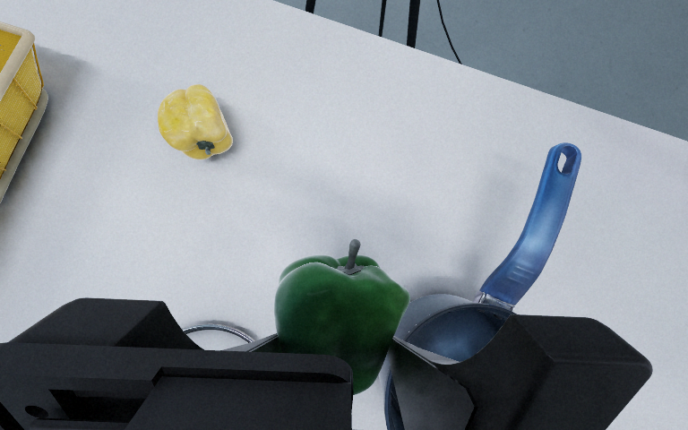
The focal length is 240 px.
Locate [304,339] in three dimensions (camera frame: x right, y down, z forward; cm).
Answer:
(-2.0, 6.2, 11.9)

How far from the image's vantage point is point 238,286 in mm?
301

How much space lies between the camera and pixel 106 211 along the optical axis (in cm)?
31.0

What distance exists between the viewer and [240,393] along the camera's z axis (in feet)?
0.113

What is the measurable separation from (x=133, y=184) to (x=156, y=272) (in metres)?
0.121

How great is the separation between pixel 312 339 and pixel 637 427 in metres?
0.451

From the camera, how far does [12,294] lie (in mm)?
295

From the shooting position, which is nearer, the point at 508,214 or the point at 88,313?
the point at 88,313

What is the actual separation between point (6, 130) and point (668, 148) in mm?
861

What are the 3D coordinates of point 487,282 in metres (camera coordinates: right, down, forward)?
(0.145, 0.068, 0.240)

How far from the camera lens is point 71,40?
340mm

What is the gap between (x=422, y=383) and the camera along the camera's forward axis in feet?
0.307

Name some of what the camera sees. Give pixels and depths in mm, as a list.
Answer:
- yellow bell pepper (197, 120): 254 mm
- green bell pepper (313, 287): 117 mm

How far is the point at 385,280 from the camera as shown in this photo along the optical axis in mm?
136

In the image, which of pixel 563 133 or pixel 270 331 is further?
pixel 563 133

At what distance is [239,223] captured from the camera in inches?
12.24

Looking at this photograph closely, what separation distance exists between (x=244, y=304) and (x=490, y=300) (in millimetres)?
280
